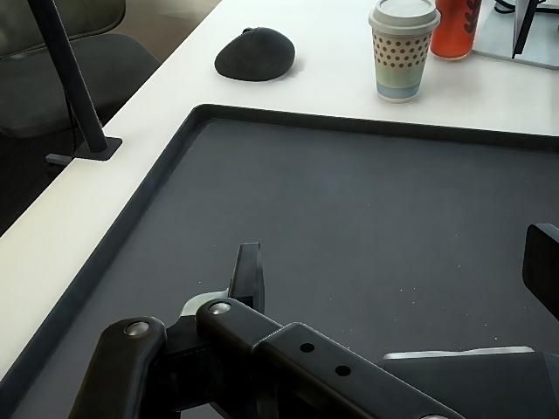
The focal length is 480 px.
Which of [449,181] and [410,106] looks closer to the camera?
[449,181]

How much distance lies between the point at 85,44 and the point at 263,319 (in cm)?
162.6

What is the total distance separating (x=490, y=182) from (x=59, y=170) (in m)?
1.63

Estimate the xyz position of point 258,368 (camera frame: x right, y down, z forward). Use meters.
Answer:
(-0.004, 0.031, 0.094)

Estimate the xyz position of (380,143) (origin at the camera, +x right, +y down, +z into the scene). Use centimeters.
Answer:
(12.8, -8.4, 60.5)

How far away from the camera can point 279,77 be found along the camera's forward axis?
0.75 meters

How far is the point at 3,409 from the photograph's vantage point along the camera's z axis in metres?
0.38

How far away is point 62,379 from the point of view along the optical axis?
1.312 ft

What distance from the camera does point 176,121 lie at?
681 mm

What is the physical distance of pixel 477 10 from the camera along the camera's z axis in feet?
2.30

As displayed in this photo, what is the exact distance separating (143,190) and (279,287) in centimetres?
20.6

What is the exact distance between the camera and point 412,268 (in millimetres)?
459

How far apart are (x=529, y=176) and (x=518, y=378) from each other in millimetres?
518

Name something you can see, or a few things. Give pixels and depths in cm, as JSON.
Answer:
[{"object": "black computer mouse", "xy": [265, 56], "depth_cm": 72.4}, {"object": "paper cup", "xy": [396, 67], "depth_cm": 63.3}]

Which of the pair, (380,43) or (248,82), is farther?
(248,82)

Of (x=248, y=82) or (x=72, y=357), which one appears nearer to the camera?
(x=72, y=357)

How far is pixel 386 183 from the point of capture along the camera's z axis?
1.803 feet

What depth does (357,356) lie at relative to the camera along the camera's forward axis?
87mm
